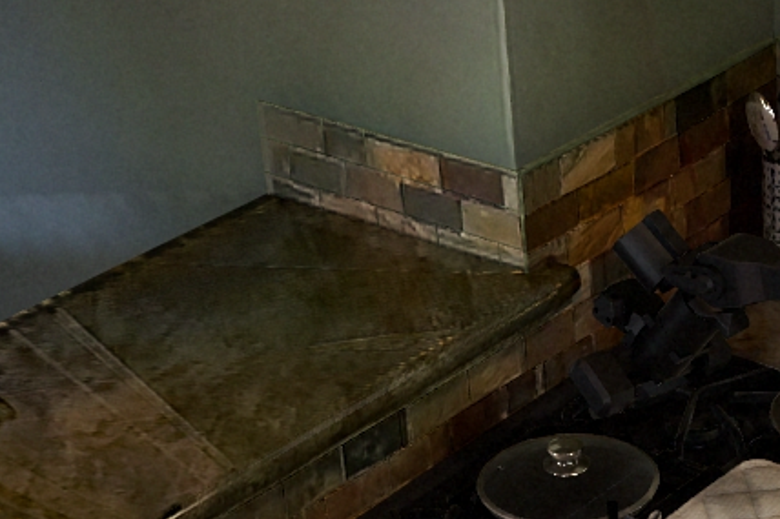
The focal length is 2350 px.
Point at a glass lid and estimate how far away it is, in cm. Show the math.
Pixel: (571, 488)
Endpoints: (477, 484), (657, 484)
Span in pixels = 657 - 477 = 180 px
True span ~ 18.9 cm
Distance from the camera = focal length * true span / span in pixels = 2350 * 18.9 / 180 = 246.8 cm
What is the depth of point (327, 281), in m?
2.749
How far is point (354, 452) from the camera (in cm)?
256.1
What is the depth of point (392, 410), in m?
2.536
